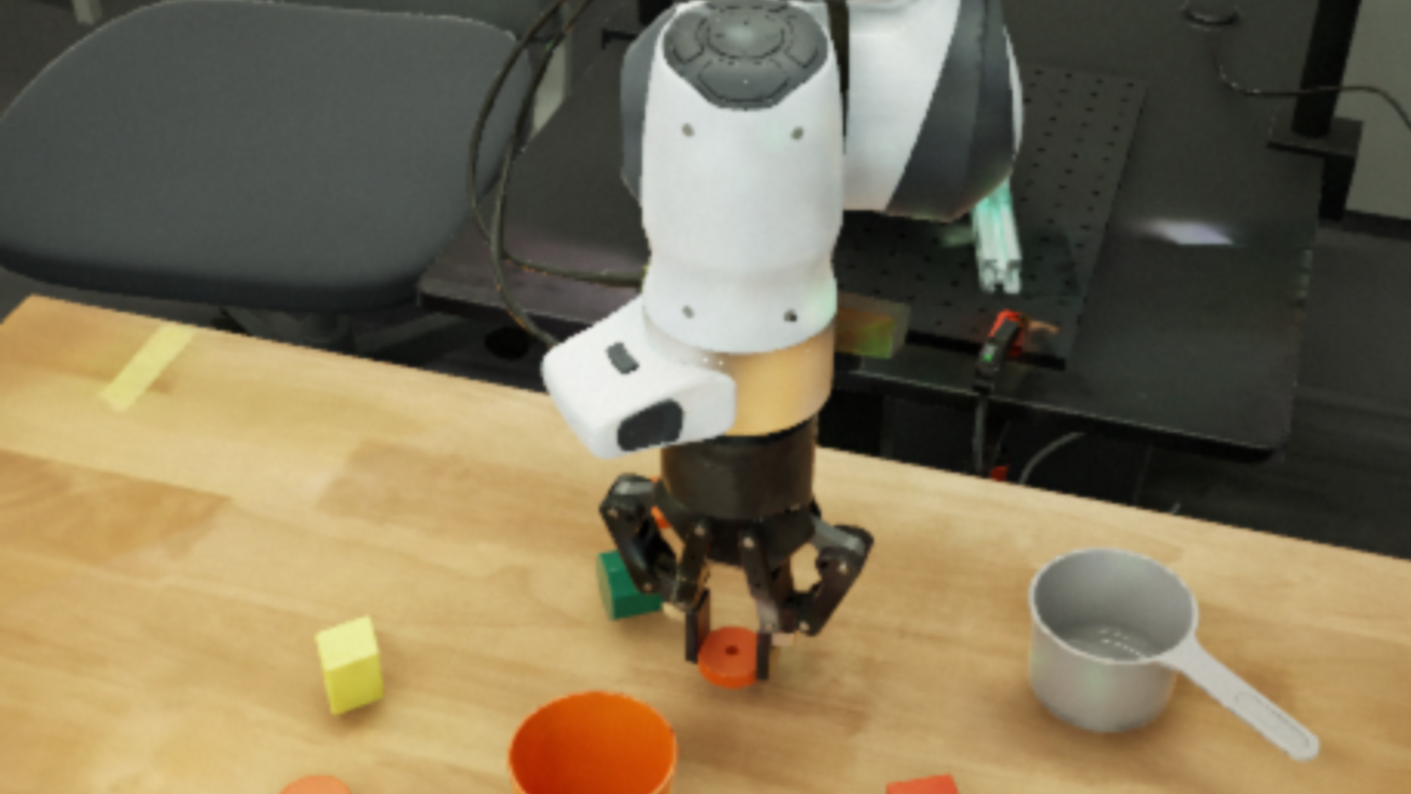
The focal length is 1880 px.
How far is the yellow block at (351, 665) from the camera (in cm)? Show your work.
Physical size ≈ 4.4 cm
Endpoints: (342, 624), (360, 707)
Size in pixels = sqrt((360 - 342)^2 + (707 - 624)^2) = 85 px
Depth = focal length * physical size / size in pixels = 1880 * 4.4 / 85 = 97.3 cm
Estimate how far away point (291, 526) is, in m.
1.084
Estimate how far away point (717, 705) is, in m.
0.984
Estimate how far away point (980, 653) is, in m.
1.019
